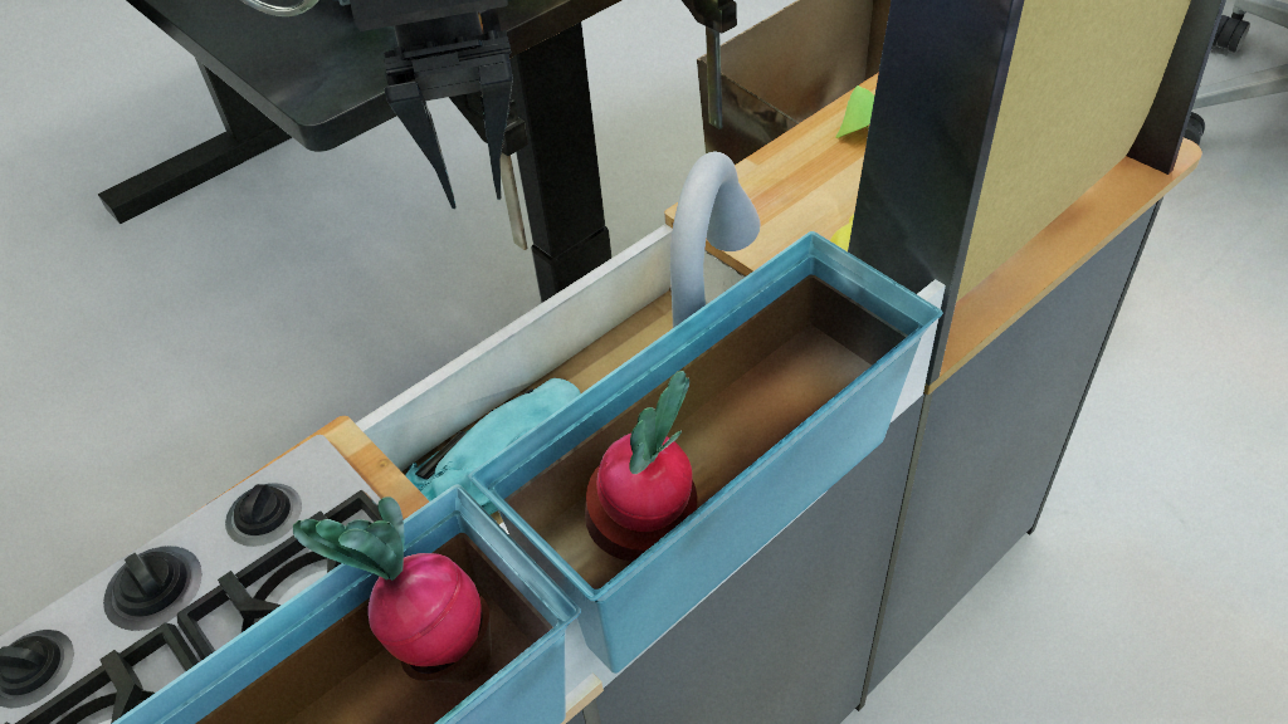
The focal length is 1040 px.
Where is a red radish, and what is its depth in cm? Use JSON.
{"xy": [629, 492], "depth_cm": 51.7}
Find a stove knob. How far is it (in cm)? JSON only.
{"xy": [263, 498], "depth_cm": 69.7}
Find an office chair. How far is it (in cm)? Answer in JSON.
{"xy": [1234, 86], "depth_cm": 175.3}
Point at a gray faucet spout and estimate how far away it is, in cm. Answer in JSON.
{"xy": [725, 209], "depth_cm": 66.2}
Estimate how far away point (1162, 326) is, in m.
1.561
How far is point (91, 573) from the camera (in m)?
1.375
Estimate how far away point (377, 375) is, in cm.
158.6
